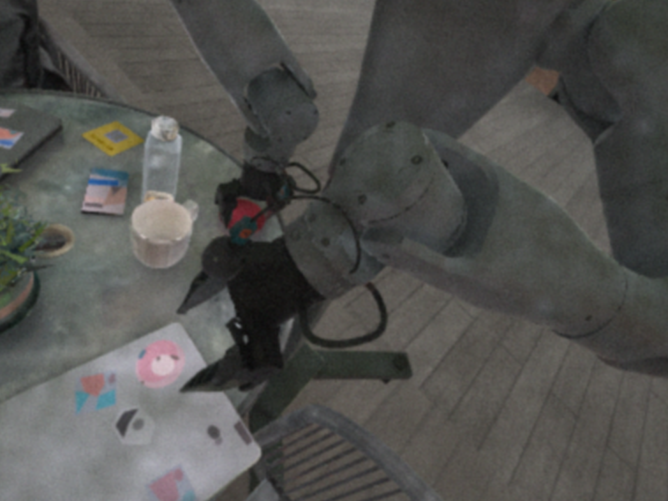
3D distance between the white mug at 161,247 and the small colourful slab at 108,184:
222 mm.
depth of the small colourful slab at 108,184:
699 mm.
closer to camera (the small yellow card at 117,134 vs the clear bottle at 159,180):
The clear bottle.
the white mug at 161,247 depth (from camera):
581 mm.
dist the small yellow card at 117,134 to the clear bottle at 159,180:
257 mm.
